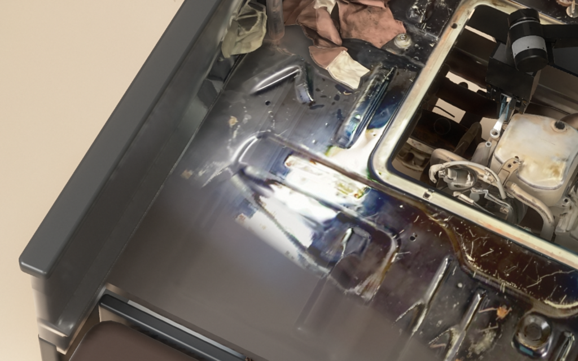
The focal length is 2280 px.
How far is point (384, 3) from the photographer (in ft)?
14.851

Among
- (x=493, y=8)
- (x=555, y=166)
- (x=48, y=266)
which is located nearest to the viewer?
(x=48, y=266)

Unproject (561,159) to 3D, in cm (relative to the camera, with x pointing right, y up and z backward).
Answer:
(53.0, 4.1, -443.8)

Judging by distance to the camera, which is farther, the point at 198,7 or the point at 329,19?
the point at 329,19

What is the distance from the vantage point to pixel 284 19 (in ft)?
14.750

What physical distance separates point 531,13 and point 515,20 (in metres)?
0.033

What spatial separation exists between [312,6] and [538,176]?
1.822ft

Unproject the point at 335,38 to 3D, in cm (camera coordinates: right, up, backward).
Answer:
(9.0, 27.9, -446.7)

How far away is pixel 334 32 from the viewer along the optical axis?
4466 mm

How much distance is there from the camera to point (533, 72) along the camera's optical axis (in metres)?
4.249

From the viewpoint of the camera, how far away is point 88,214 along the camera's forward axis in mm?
3963

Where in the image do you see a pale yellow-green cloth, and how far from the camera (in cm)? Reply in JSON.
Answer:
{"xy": [247, 26], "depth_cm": 436.3}

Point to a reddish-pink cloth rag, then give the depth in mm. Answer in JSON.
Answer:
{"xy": [372, 20], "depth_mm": 4519}

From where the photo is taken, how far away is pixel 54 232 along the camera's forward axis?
3.924 metres

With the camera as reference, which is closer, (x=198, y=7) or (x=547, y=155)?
(x=198, y=7)

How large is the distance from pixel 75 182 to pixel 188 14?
1.315 ft

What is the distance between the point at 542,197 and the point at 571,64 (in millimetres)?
438

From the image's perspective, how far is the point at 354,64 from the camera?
14.644ft

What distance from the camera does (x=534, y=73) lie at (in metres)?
4.248
